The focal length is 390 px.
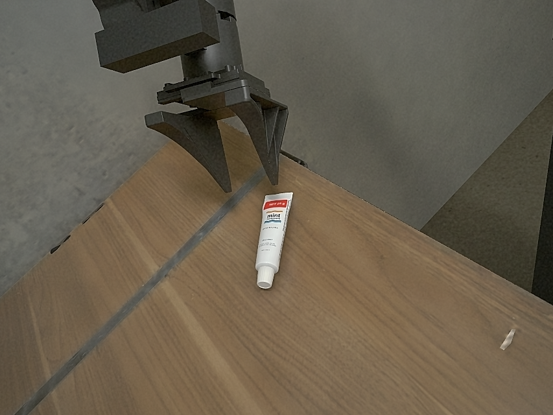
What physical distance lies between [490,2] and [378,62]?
15.60 inches

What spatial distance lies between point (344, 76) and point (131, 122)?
1.478 feet

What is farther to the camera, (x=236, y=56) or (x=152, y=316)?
(x=152, y=316)

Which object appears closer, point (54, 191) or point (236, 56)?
point (236, 56)

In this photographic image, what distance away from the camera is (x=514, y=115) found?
1364 mm

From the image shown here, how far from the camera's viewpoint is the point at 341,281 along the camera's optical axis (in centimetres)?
37.3

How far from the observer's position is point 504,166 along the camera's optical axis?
135.0cm

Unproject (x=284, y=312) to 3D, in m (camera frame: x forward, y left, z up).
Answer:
(0.378, -0.008, -0.101)

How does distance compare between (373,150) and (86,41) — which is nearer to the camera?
(86,41)

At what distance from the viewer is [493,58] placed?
112.7cm

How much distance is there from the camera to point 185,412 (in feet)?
1.181

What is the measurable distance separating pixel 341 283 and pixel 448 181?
106.6 cm

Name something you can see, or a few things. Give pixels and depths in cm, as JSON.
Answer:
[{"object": "toothpaste tube", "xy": [271, 243], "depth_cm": 40.5}]

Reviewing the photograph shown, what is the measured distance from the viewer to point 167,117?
33.9 centimetres

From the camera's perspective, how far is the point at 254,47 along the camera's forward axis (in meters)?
0.670

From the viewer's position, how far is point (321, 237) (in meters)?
0.411

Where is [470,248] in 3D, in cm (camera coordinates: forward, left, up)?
(123.8, -60.2, -12.6)

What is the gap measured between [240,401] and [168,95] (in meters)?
0.275
